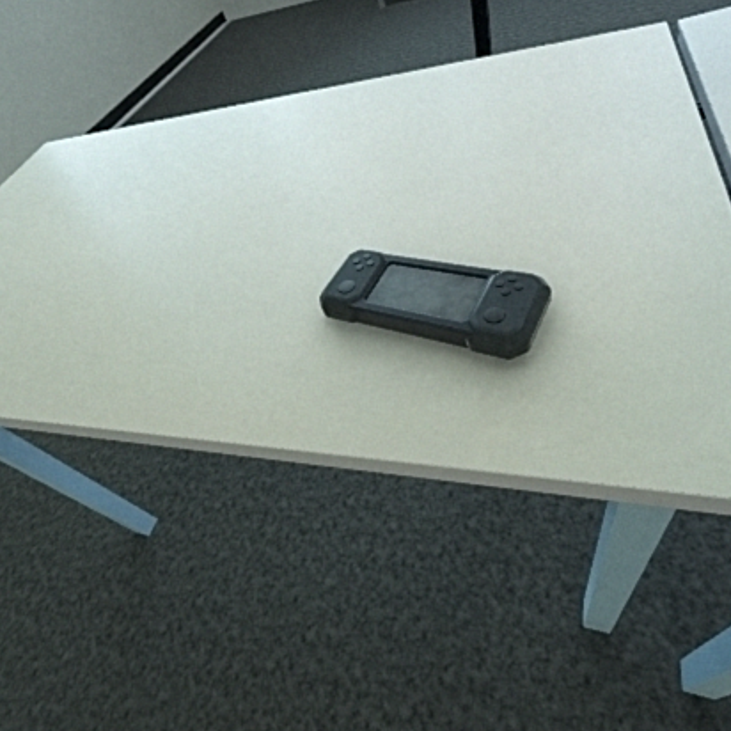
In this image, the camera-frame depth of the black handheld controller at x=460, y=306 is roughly 41.6 cm.
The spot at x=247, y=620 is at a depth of 107.4 cm.
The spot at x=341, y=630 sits 100.6 cm from the camera.
